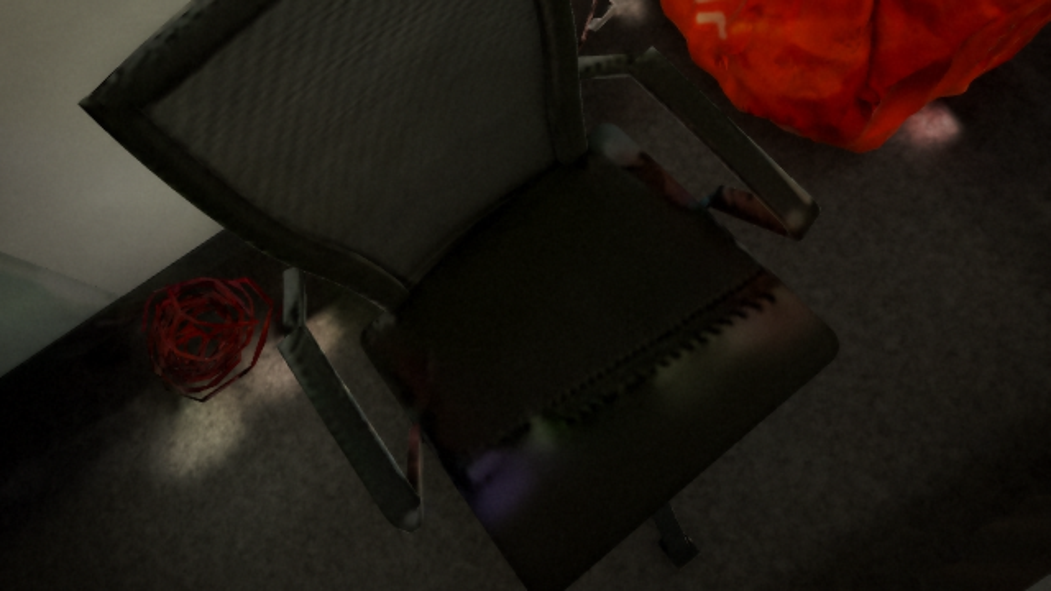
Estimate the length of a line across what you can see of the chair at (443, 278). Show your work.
Physical span ≈ 57.6 cm
Edges: (300, 385), (698, 90)
Span in pixels = sqrt((698 - 300)^2 + (385 - 90)^2) = 495 px
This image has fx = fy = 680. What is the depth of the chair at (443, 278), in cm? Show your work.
Depth = focal length * physical span / span in pixels = 680 * 57.6 / 495 = 79.1 cm
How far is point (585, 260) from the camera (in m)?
0.94
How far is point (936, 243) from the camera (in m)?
1.29
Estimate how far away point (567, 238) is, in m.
0.96
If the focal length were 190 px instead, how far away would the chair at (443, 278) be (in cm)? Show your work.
Depth = focal length * physical span / span in pixels = 190 * 57.6 / 495 = 22.1 cm
